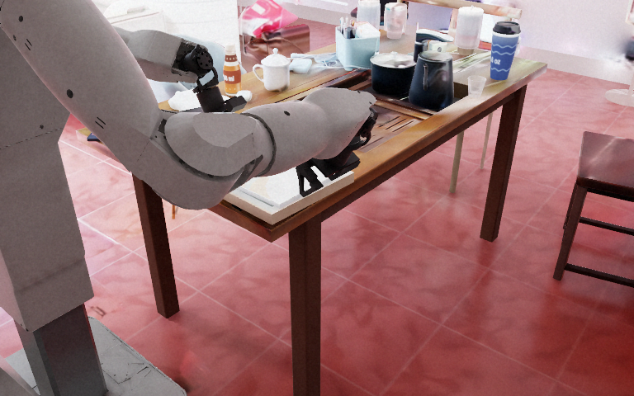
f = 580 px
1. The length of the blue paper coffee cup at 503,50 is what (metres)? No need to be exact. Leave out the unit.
0.2
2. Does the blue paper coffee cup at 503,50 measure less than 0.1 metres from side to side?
Yes
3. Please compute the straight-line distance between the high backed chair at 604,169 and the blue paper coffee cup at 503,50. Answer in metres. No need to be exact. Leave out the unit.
0.6
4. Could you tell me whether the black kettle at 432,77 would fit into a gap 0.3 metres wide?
Yes
